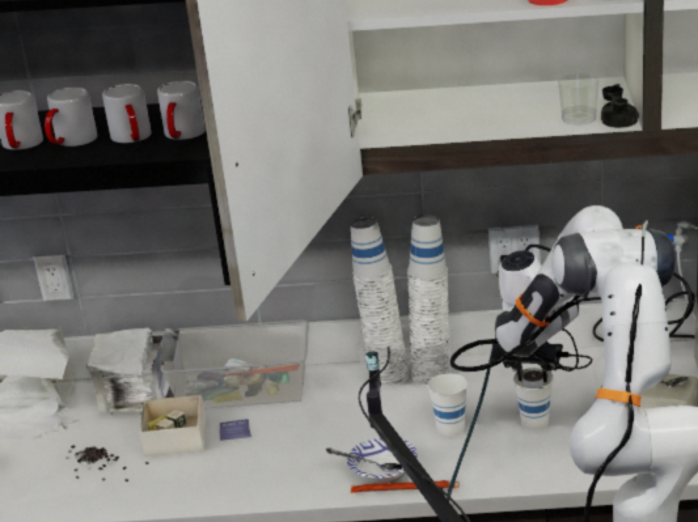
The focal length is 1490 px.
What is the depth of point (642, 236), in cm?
252.0
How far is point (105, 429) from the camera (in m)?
3.347
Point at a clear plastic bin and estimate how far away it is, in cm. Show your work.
Position in the image: (290, 352)
Endpoints: (161, 370), (305, 360)
Apparent size = √((305 − 161)² + (370 − 360)²) = 144 px
Physical size ≈ 31.9 cm
Distance = focal length × physical size ÷ apparent size = 1490 × 31.9 ÷ 144 = 330.1 cm
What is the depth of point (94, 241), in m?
3.369
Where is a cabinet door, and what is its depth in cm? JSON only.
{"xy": [284, 155], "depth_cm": 255.7}
